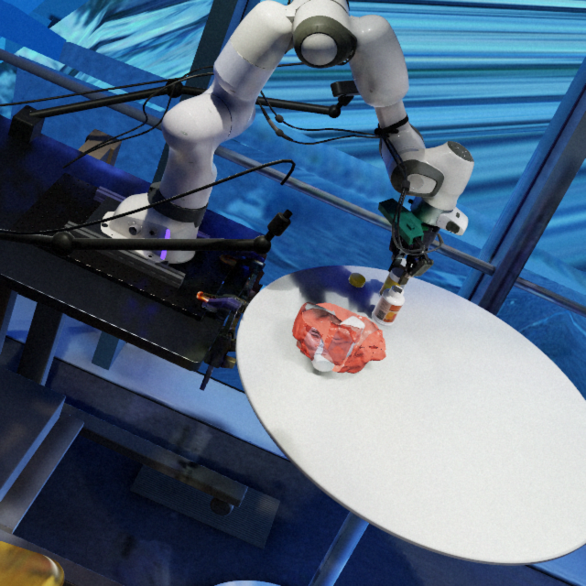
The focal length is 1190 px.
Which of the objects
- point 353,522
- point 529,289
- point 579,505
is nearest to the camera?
point 579,505

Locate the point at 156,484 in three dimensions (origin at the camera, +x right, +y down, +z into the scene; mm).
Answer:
(-417, 585, 3625)

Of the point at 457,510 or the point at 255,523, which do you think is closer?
the point at 457,510

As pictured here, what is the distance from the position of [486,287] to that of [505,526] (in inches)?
48.90

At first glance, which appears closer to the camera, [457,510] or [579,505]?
[457,510]

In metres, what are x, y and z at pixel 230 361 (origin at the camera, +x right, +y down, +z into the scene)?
(-0.139, 0.151, 2.630)

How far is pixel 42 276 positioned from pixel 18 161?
43.7cm

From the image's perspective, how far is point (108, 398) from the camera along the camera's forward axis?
3860 millimetres

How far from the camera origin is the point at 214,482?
3.555 m

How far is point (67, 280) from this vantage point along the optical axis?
8.231ft

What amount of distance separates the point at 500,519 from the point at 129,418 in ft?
5.586

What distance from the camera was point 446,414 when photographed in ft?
8.566

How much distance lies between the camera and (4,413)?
10.885 feet

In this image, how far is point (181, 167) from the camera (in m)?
2.506

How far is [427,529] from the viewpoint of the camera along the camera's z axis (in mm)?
2302

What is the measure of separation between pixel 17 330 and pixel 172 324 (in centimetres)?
158.0

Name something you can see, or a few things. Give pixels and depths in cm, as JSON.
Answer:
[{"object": "red plastic bag", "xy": [327, 323], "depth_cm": 271.0}, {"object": "white bottle", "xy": [387, 307], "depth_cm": 275.4}]

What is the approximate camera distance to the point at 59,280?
2.499 meters
